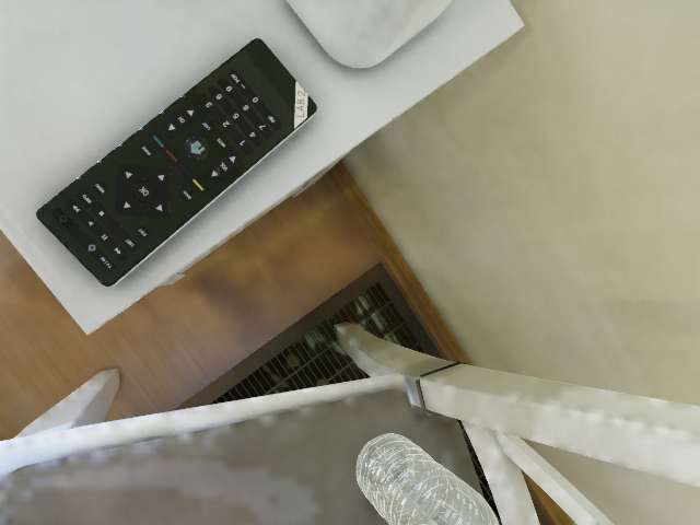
Query: Which of the surface at (252, 302) and the surface at (422, 378) is the camera farther from?
Result: surface at (252, 302)
Query: is the surface at (19, 104) closer than 60 centimeters to the camera
Result: yep
Query: What's the distance to the black remote at (158, 206) from the camera position? Measure in cm. Just the number.
Result: 29.4
Query: Let me know the depth of the surface at (253, 369). Measure in cm. Just the number.
Result: 95.5
